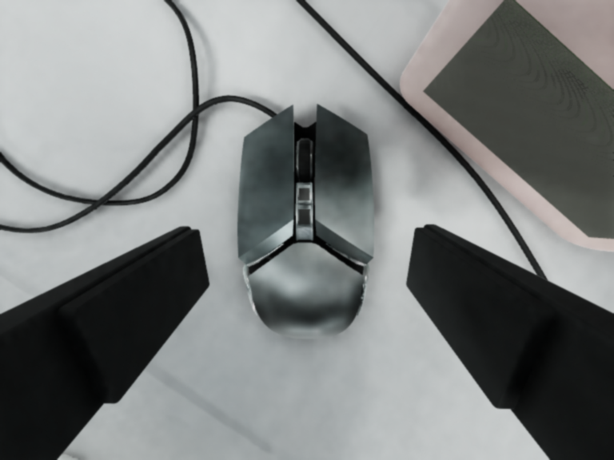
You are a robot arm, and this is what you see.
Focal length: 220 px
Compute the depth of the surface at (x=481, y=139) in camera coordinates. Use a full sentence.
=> The depth of the surface at (x=481, y=139) is 4.0 in.
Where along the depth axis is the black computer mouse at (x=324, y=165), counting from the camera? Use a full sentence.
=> In this image, the depth of the black computer mouse at (x=324, y=165) is roughly 3.7 in.
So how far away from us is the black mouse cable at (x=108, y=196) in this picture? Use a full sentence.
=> The distance between the camera and the black mouse cable at (x=108, y=196) comes out to 4.7 in.
